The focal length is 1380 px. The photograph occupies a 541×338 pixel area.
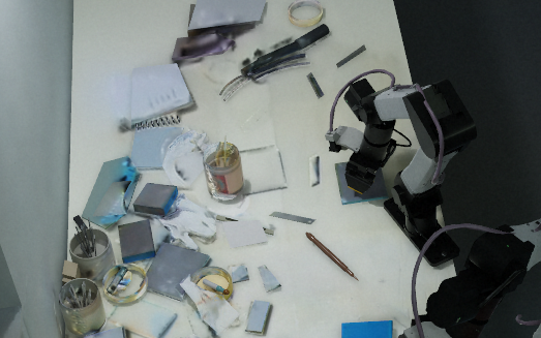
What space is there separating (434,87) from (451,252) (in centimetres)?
40.2

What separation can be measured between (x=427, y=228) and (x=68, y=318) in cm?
73.9

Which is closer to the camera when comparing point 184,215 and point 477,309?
point 477,309

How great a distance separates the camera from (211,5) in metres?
3.37

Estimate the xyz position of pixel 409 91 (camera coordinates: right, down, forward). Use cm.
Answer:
(26.0, -14.6, 258.6)

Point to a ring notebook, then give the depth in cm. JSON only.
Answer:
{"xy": [157, 85], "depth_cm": 320.1}

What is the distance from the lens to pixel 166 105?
3.15 meters

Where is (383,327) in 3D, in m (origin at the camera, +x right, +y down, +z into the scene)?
(0.217, 0.305, 2.654)

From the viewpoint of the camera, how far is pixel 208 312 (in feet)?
8.93

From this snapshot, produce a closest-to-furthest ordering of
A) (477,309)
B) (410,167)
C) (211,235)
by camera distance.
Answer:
(477,309), (410,167), (211,235)

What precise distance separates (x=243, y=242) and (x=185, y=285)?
17.0cm

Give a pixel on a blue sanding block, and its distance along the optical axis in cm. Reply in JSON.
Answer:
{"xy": [355, 333], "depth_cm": 265.0}

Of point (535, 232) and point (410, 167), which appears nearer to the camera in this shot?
point (535, 232)

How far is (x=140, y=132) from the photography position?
3.11m

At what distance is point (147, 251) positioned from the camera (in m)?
2.84

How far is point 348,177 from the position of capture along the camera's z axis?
2.87 metres

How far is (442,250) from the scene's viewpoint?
9.119ft

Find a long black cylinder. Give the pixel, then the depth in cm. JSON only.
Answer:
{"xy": [317, 31], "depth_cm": 326.1}

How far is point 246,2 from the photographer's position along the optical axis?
3370 millimetres

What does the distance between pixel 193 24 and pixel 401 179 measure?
2.728ft
